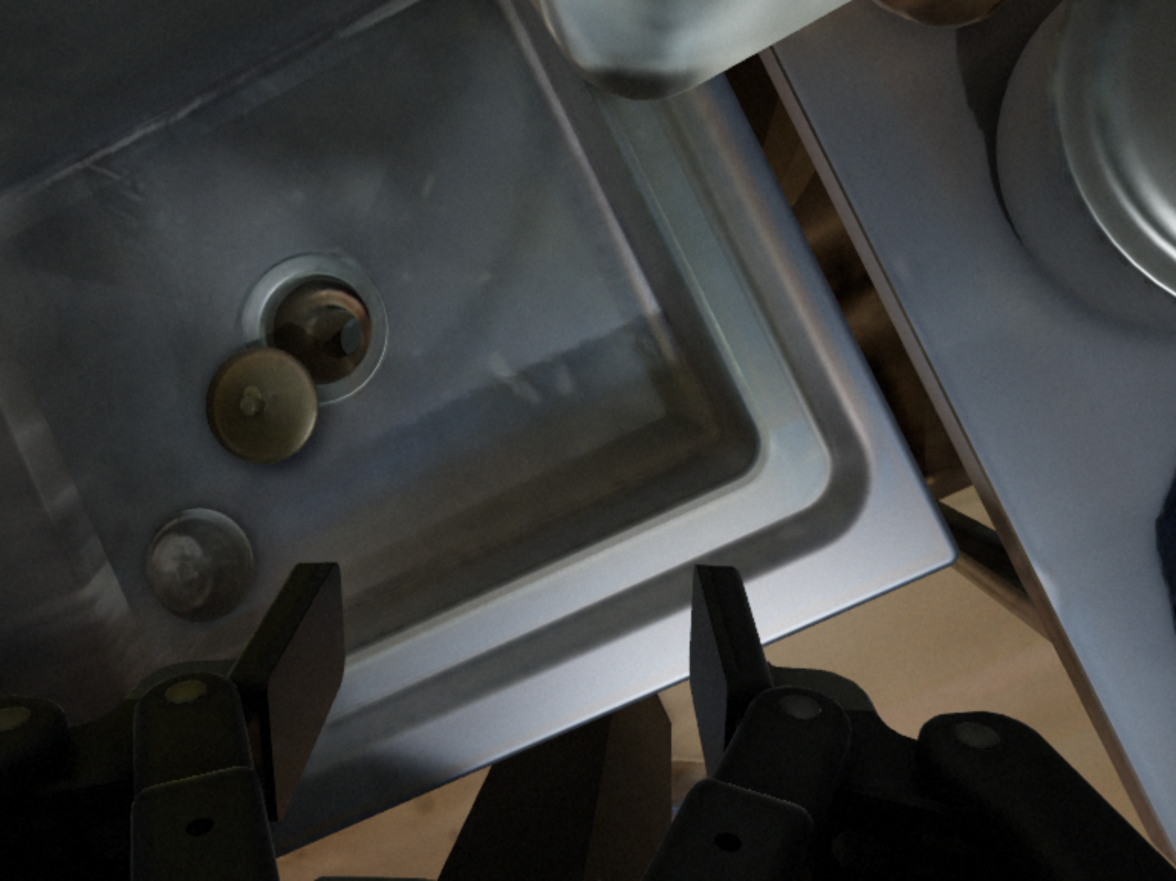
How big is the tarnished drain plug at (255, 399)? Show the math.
Physical size ~ 8.5 cm
Opposite edges: (221, 365), (302, 446)
Size in the image = sqrt((302 - 221)**2 + (446 - 365)**2) = 115 px
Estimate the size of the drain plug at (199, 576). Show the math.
Physical size ~ 8.4 cm
Opposite edges: (199, 507), (199, 622)
Size in the image = 622 - 507 = 115 px
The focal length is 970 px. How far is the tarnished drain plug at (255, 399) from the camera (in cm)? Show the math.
Distance = focal length * physical size / size in the image = 970 * 8.5 / 115 = 71.7 cm
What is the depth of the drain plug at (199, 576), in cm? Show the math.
Distance = focal length * physical size / size in the image = 970 * 8.4 / 115 = 70.9 cm
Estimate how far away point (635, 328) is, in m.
0.674
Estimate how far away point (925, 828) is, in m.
0.104
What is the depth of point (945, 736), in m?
0.107
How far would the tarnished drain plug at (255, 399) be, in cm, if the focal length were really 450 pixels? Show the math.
Distance = focal length * physical size / size in the image = 450 * 8.5 / 115 = 33.3 cm
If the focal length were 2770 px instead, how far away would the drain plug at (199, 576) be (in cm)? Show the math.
Distance = focal length * physical size / size in the image = 2770 * 8.4 / 115 = 202.3 cm
